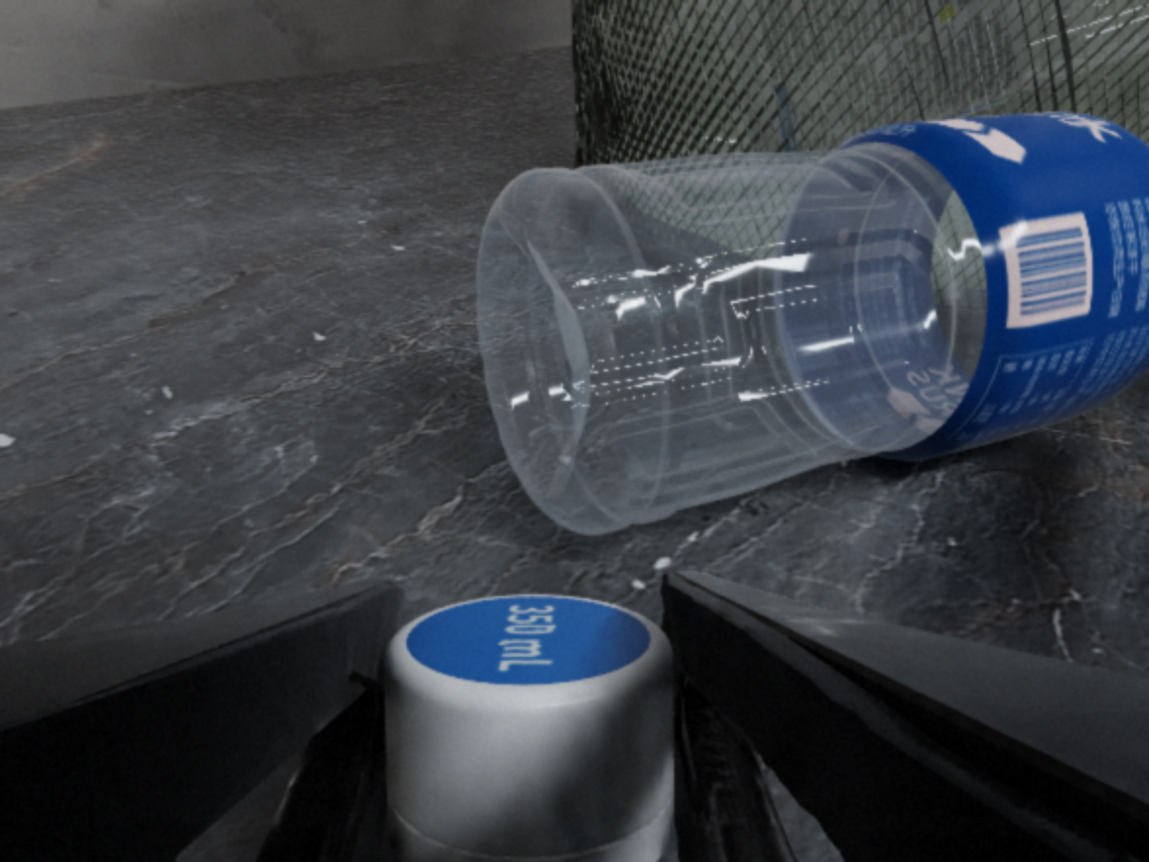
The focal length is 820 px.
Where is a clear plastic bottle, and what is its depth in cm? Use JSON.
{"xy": [1028, 323], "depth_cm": 13.4}
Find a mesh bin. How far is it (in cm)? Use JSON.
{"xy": [595, 92], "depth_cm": 24.8}
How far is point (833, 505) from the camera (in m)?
0.164
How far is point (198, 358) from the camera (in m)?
0.201
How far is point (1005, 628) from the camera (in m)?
0.140
